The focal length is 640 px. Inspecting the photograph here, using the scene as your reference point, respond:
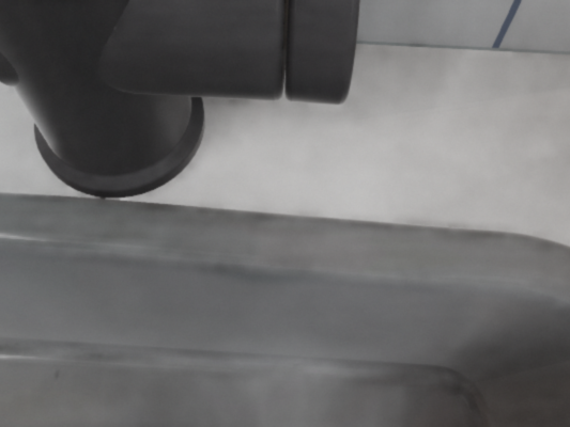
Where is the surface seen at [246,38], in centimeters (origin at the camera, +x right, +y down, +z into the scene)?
(-0.6, -2.6, 9.5)

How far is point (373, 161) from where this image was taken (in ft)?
0.457

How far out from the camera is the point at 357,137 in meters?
0.142

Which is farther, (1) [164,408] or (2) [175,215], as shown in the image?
(1) [164,408]

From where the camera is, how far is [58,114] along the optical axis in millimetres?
111

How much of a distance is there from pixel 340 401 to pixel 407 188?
0.240 feet

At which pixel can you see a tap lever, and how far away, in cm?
(310, 81), 10.0 cm

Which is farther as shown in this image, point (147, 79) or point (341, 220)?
point (341, 220)

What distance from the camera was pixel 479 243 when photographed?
125mm

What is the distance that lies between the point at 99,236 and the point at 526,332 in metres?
0.092

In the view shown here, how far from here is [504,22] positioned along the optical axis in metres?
0.144

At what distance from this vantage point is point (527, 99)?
0.147m

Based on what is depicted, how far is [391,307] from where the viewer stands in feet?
0.447

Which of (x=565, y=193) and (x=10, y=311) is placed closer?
(x=565, y=193)

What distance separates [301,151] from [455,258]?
40 millimetres

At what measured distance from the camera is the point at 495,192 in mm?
136

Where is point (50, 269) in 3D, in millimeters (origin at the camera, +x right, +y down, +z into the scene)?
(-49, 12, 132)

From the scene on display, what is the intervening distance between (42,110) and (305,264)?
0.183ft
